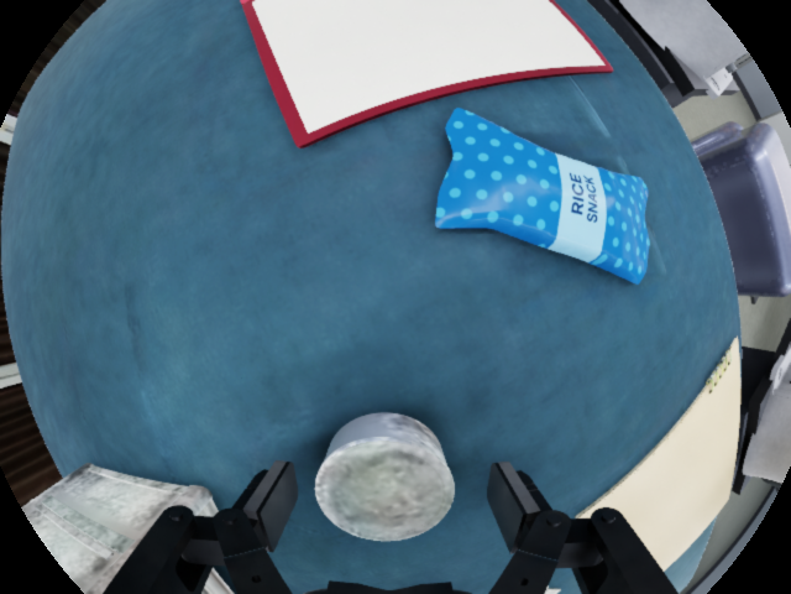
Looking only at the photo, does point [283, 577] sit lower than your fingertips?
yes

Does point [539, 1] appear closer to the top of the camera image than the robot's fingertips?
yes

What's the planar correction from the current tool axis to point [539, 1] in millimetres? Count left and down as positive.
(-108, -297)

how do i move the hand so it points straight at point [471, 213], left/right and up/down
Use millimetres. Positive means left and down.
(-33, -114)

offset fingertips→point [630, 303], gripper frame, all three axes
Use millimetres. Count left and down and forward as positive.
(-135, -75, +19)

